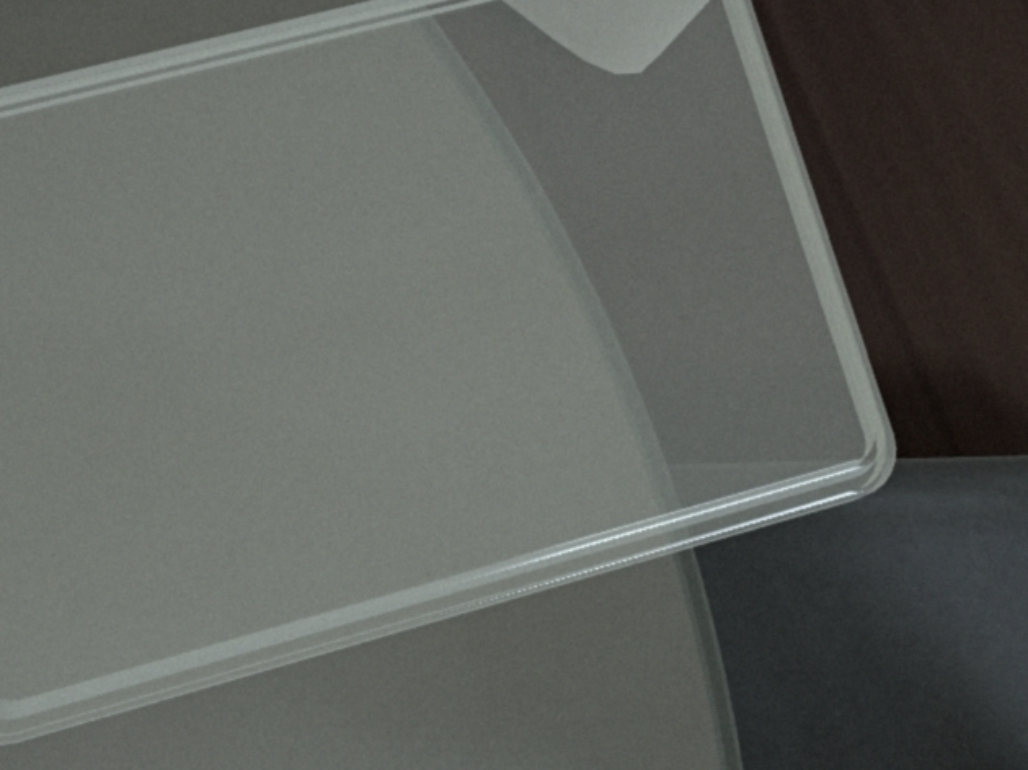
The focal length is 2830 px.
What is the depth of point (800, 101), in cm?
132.2
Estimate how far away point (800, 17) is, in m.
1.33
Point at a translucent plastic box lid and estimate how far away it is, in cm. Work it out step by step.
Location: (67, 338)
Endpoints: (265, 26), (435, 621)
Size in the image = sqrt((435 - 265)**2 + (621 - 26)**2) = 619 px
Physical size ~ 10.8 cm
Distance = focal length * physical size / size in the image = 2830 * 10.8 / 619 = 49.4 cm
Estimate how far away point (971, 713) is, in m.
1.08
